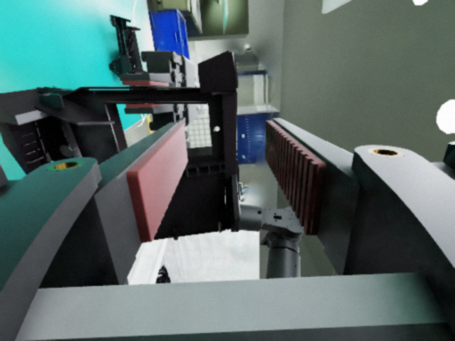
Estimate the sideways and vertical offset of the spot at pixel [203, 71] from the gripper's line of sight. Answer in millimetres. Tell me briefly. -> Move 15 millimeters left and 37 millimeters up to align with the spot at pixel [203, 71].
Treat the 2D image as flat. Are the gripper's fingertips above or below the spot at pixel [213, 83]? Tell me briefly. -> In the 2D image, the gripper's fingertips are below the spot at pixel [213, 83].
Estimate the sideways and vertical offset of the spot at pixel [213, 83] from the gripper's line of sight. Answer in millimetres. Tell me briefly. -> Move 8 millimeters left and 30 millimeters up to align with the spot at pixel [213, 83].
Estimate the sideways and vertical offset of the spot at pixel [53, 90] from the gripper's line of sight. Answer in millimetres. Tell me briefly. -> Move 135 millimeters left and 24 millimeters up to align with the spot at pixel [53, 90].
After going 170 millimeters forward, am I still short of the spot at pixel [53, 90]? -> No
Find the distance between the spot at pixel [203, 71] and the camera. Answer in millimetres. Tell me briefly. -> 162 millimeters, roughly.
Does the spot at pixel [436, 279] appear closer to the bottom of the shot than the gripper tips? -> Yes.
